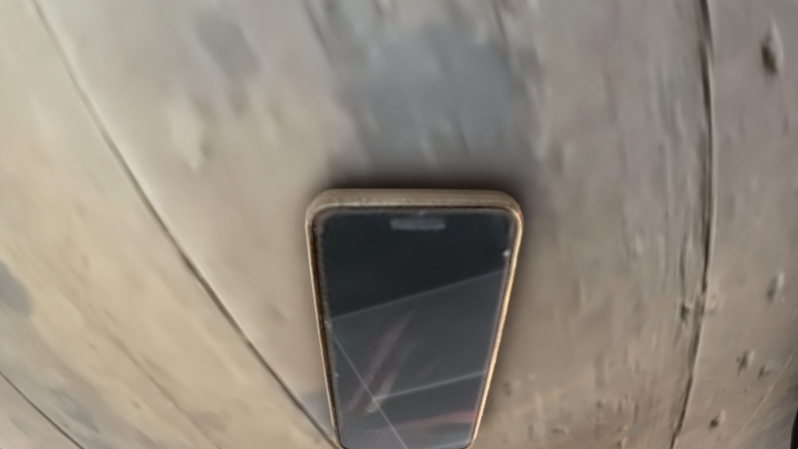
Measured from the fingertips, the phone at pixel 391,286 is 61 millimeters away.
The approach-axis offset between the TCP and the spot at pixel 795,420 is 51 millimeters.
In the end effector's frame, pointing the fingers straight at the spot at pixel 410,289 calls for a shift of 1 millimeter to the right and 54 millimeters up.
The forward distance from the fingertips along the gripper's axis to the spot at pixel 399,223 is 16 millimeters.
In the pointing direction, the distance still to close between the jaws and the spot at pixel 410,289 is 26 millimeters.
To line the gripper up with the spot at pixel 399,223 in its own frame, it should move 4 millimeters to the left and 80 millimeters up.
